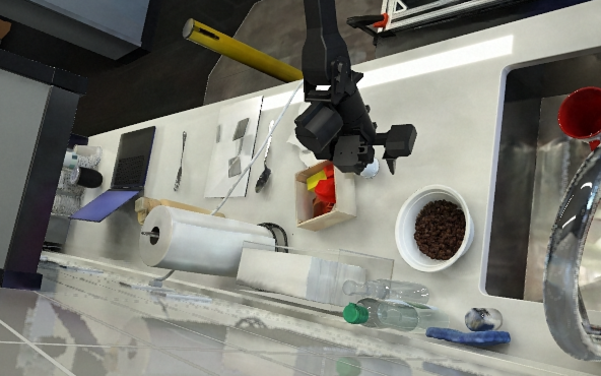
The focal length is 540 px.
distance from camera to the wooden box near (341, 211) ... 1.138 m
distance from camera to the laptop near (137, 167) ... 2.078 m
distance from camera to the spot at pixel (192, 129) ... 1.832 m
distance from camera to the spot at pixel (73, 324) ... 0.523 m
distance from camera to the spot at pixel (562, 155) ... 1.047 m
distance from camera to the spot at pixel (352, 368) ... 0.546 m
